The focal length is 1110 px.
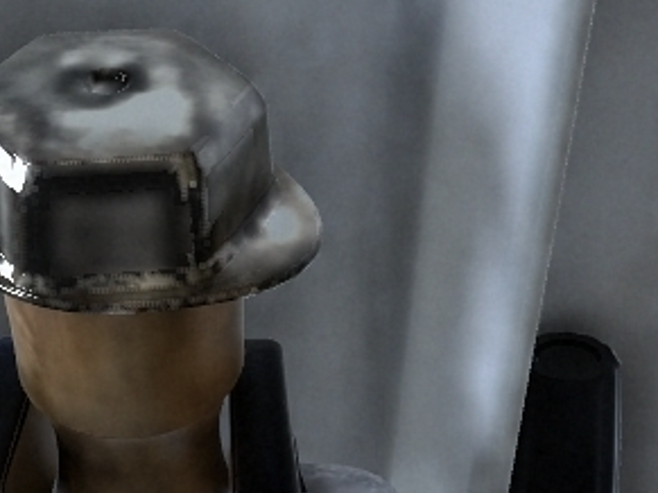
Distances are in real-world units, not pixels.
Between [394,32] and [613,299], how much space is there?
0.188 feet

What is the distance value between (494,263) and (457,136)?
2.1 cm

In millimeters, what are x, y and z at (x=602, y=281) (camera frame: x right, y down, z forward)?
(43, 6, 179)

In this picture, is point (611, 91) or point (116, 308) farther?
point (611, 91)

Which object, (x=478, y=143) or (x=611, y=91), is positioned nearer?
(x=478, y=143)

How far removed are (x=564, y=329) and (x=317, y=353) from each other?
4.0 centimetres

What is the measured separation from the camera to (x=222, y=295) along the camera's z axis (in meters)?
0.111

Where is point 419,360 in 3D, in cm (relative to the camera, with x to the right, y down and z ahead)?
(1.3, 1.7, 16.7)

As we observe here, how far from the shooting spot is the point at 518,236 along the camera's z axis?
0.129m

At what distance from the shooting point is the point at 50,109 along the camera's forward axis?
110 mm

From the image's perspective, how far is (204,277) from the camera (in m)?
0.112

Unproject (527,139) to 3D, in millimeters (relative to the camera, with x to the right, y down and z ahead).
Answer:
(22, -12, 124)

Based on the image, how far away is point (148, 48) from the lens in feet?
0.399

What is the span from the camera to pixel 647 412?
0.191 meters

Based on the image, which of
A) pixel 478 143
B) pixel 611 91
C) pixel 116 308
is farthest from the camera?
pixel 611 91

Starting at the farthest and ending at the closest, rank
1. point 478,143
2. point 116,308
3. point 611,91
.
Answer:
1. point 611,91
2. point 478,143
3. point 116,308

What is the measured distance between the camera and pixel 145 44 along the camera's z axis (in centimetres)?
12.2

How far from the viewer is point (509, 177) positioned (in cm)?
12.9

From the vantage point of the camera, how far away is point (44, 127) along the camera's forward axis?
0.354 ft

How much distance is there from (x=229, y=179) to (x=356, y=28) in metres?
0.052

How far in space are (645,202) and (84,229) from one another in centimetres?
9.8

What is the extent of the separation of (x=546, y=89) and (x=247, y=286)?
3.8 centimetres
